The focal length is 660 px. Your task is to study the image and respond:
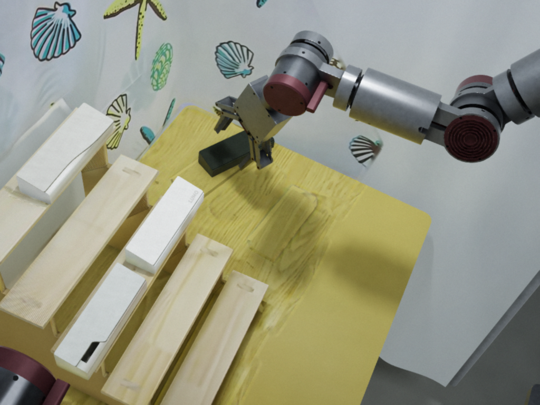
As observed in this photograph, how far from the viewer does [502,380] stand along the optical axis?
6.369 ft

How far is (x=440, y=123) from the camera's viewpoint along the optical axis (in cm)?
88.2

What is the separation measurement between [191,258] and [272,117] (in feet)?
0.859

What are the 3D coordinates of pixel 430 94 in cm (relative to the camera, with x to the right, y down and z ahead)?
(21.2, -14.3, 87.3)

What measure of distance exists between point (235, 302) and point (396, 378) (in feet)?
3.211

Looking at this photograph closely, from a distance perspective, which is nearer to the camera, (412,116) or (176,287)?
(412,116)

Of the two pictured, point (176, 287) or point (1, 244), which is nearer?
point (1, 244)

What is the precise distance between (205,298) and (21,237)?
30.1 cm

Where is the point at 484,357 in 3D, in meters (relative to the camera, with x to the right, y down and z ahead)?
(0.645, 0.466, 1.982)

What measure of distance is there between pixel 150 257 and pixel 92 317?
0.125 metres

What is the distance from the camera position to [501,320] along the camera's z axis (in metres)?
1.620

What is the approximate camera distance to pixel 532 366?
198.3 centimetres

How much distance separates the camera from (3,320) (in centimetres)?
93.0

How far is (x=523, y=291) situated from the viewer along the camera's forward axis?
4.987 ft

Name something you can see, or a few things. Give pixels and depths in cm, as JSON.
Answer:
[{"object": "white flat case", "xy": [89, 335], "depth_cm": 86.0}, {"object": "white rectangular box", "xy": [66, 145], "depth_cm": 90.4}]

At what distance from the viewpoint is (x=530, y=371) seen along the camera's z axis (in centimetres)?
197.1

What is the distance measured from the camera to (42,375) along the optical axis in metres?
0.539

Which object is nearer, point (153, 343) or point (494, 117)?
point (494, 117)
